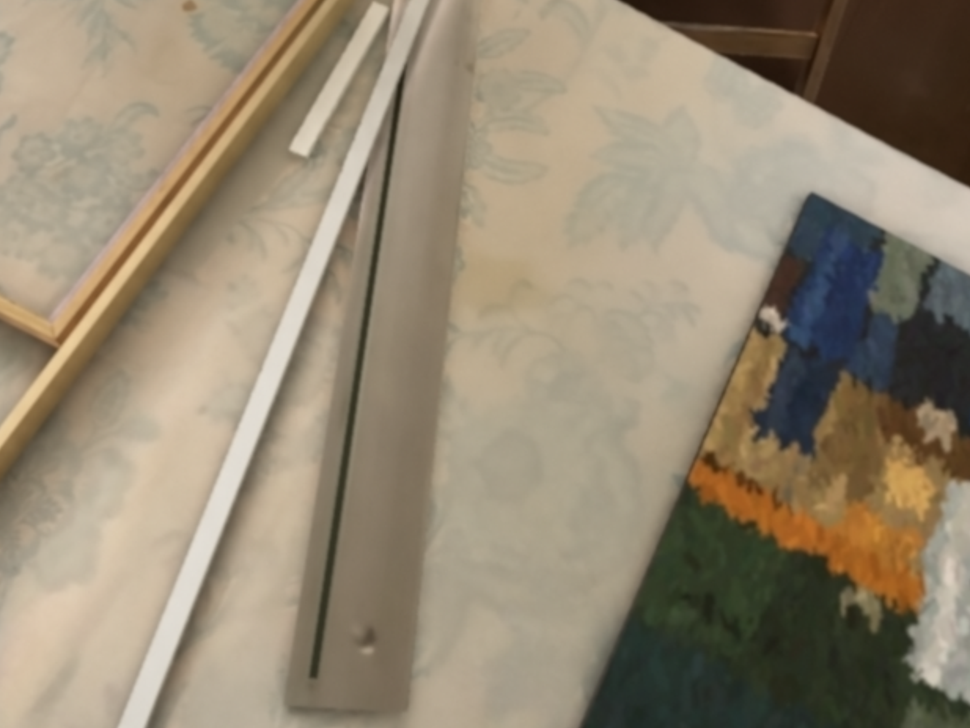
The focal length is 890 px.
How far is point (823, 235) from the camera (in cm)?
52.7
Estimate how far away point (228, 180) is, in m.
0.487
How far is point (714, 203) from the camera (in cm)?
53.2
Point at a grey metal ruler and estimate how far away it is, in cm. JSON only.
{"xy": [387, 511], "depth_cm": 42.8}
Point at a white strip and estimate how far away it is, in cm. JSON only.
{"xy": [346, 65], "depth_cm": 52.3}
